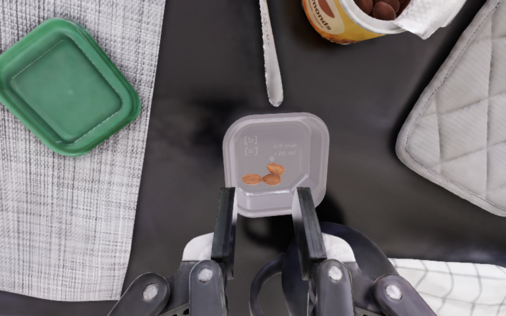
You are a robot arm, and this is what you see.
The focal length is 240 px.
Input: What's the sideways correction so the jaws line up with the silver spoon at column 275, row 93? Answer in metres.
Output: Should be 0.013 metres right.
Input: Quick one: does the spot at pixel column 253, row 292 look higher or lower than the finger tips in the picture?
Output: In the picture, the spot at pixel column 253, row 292 appears lower than the finger tips.
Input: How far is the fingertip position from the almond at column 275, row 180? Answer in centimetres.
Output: Approximately 10.8 centimetres.
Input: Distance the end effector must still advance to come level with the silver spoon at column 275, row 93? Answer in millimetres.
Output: Approximately 116 millimetres.
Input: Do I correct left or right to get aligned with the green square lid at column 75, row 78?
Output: Left, no doubt.
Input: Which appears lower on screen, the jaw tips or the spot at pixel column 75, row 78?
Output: In the frame, the jaw tips appear lower than the spot at pixel column 75, row 78.
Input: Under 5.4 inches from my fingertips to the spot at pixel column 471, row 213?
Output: Nope.
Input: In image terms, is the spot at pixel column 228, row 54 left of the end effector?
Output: Yep.
